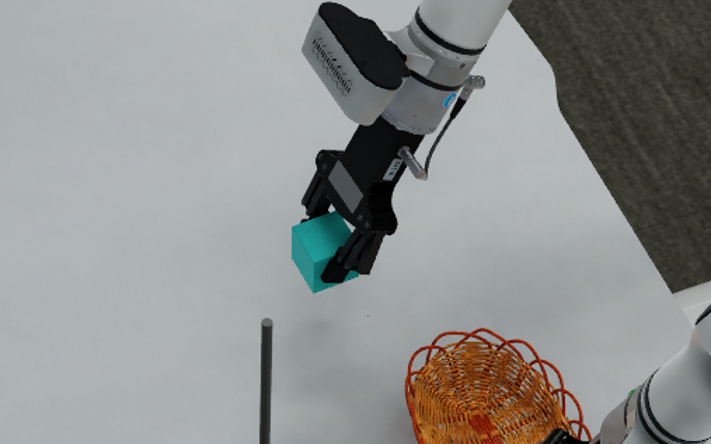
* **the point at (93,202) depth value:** 2.47m
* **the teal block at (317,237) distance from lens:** 2.32m
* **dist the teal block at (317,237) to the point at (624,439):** 0.39m
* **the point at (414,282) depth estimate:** 2.43m
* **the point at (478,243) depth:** 2.45m
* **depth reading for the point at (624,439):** 2.02m
